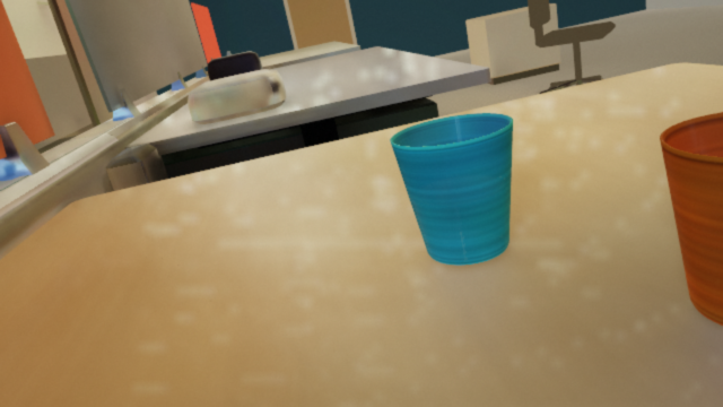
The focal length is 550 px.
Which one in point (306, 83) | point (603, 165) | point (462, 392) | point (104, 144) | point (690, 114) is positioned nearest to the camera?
point (462, 392)

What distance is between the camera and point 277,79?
1177 mm

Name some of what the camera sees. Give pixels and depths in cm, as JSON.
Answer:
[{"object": "pale rounded container", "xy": [207, 107], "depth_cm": 113.3}, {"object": "teal-blue plastic cup", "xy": [460, 149], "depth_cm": 31.1}]

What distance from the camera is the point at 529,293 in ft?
0.99

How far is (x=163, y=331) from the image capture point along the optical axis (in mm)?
347

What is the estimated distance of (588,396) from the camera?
0.22m

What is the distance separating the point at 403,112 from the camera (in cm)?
127.8

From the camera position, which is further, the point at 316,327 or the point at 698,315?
the point at 316,327

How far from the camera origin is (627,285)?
29.0 cm

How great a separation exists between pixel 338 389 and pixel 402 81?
3.198ft

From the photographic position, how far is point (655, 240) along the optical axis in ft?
1.08

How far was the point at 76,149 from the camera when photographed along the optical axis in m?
0.92

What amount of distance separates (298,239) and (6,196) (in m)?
0.44

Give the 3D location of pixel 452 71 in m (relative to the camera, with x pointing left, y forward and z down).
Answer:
(-0.192, 1.156, -0.278)

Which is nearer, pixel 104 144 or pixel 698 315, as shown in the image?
pixel 698 315

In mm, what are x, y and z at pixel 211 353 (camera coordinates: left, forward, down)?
(85, 311, 85)

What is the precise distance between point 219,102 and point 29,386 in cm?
87.8

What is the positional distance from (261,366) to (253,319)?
0.178ft
